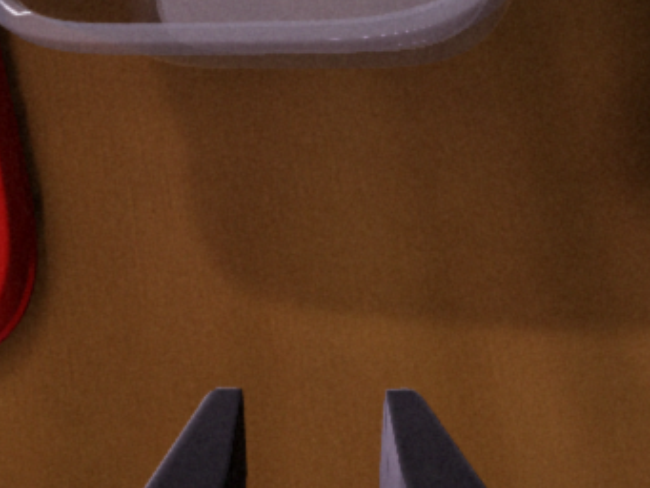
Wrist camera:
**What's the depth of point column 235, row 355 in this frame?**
Depth: 23.4 centimeters.

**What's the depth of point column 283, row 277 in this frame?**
Depth: 23.4 centimeters.

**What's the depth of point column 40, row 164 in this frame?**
Depth: 25.9 centimeters.

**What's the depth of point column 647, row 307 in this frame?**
Depth: 20.9 centimeters.

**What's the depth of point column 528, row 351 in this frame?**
Depth: 21.4 centimeters.

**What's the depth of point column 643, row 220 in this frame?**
Depth: 21.2 centimeters.

